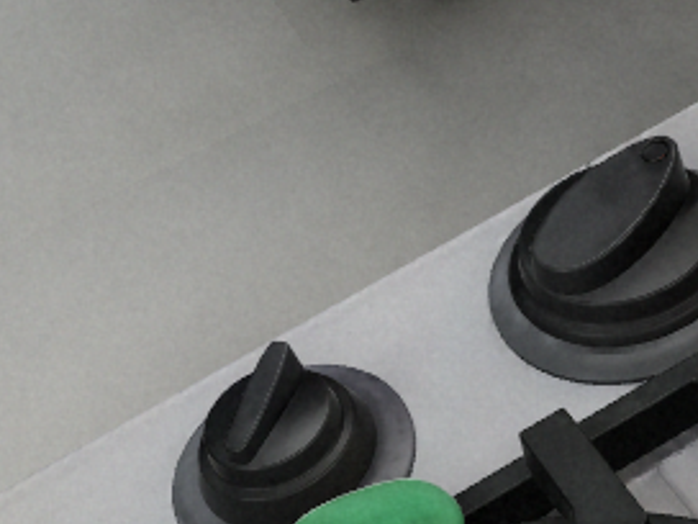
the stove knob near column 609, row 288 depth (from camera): 0.34 meters.
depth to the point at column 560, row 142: 1.29 meters.
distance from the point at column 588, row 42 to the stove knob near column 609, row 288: 1.04 meters.
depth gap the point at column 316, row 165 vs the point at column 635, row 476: 1.03 meters.
